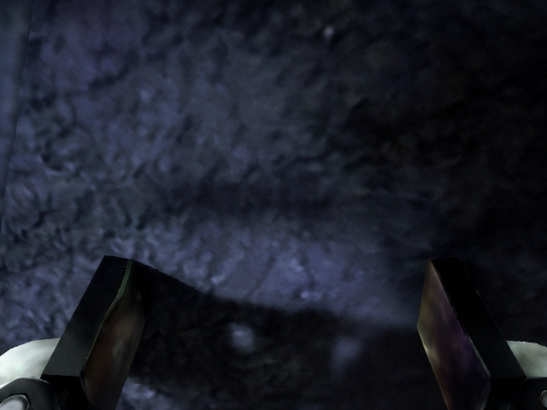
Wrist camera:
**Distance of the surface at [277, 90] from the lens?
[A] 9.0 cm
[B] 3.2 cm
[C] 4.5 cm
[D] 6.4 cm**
A

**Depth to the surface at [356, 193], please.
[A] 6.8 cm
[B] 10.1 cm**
B

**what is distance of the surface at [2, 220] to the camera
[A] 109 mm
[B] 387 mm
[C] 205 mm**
A

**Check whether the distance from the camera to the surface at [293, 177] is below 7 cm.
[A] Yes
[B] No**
B

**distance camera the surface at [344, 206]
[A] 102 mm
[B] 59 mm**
A

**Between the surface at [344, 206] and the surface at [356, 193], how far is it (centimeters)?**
0.4 cm

